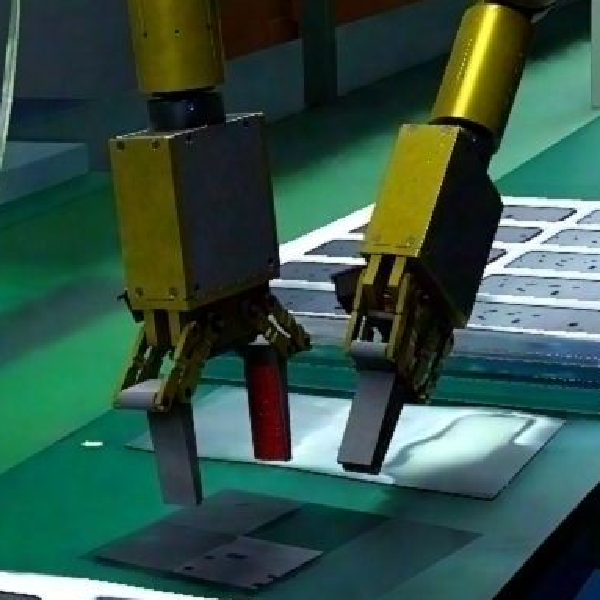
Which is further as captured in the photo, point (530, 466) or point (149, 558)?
point (530, 466)

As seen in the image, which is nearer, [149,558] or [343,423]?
[149,558]

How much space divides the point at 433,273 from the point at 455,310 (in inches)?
1.71

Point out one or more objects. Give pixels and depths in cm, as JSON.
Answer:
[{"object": "transparent sheet", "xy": [351, 563], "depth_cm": 120.6}]

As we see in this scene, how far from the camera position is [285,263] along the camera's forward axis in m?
1.781

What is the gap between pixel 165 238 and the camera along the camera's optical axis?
111.2 centimetres

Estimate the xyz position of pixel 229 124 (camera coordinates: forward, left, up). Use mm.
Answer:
(1144, 38, 95)

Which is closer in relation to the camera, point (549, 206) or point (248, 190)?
point (248, 190)

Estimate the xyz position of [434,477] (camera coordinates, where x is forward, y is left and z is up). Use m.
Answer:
(1.363, -0.087, -0.115)

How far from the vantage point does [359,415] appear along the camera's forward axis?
1266 mm

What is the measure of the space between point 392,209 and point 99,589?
317 mm

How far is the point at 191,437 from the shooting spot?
1132 millimetres

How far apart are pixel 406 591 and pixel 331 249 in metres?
0.698

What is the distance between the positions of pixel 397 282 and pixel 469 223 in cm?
8.7

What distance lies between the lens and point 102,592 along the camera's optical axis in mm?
1112

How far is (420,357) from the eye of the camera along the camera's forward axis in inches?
50.80

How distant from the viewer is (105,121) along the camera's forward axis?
308.8 centimetres

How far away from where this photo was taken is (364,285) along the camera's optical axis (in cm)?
127.2
